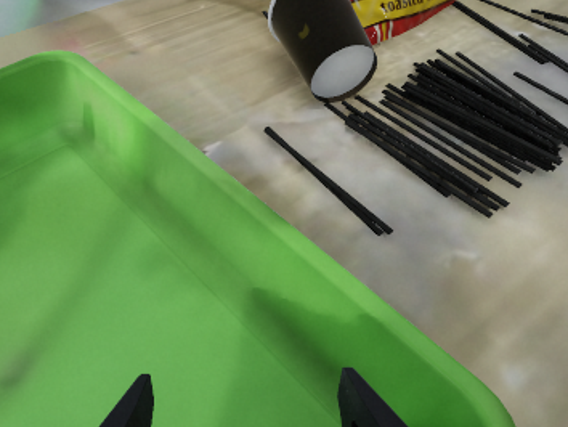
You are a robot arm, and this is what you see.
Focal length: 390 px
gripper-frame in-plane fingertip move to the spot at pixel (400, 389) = 68 millimetres to the right, then 39 millimetres down
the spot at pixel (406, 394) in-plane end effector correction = 70 millimetres to the right, then 39 millimetres down
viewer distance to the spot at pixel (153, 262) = 236 millimetres
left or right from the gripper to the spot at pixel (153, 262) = Left
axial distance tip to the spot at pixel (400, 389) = 28 millimetres
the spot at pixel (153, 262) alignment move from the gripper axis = 52 millimetres to the left, then 29 millimetres down
